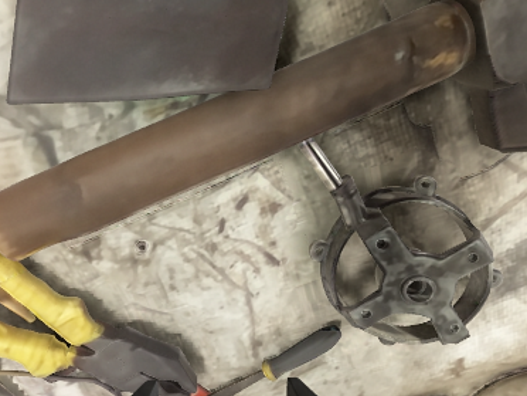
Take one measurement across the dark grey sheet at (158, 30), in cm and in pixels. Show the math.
Real span ≈ 12.2 cm
Edges: (12, 32), (283, 30)
Span in pixels = √((283 - 12)² + (32 - 30)²) = 271 px
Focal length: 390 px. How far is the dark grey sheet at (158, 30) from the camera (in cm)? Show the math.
Distance from the camera = focal length × real span / span in pixels = 390 × 12.2 / 271 = 17.6 cm
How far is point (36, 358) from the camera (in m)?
0.23
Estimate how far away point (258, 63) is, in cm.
16.4
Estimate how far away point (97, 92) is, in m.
0.18
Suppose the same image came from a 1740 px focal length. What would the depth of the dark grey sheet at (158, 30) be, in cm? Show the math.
Distance from the camera = focal length × real span / span in pixels = 1740 × 12.2 / 271 = 78.3 cm
